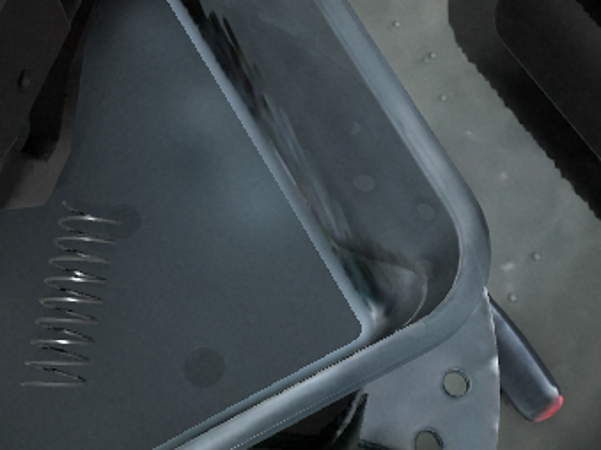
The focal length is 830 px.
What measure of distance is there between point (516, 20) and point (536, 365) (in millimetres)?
176

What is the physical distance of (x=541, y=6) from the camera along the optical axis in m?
0.401

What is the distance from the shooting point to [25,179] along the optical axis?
0.145 metres

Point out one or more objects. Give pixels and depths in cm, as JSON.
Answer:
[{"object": "coil spring", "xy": [48, 341], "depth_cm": 17.8}]

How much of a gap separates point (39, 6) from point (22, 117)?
11mm

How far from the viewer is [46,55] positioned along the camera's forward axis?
7.9 centimetres

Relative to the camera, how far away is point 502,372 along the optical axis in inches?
16.97

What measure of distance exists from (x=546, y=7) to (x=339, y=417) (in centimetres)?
27.3

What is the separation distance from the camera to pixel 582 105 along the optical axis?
40.7 cm

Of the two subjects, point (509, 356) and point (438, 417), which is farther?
point (509, 356)

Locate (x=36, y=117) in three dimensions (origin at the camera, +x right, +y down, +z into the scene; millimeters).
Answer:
(-50, -20, 156)

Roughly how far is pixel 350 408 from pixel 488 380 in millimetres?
35

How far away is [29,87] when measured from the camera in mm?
77

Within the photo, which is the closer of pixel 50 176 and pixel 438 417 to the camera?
pixel 50 176

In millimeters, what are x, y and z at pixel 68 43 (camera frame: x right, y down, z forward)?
(-39, -31, 140)

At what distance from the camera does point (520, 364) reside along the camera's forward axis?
16.83 inches

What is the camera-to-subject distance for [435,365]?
20.6 centimetres

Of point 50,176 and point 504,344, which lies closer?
point 50,176
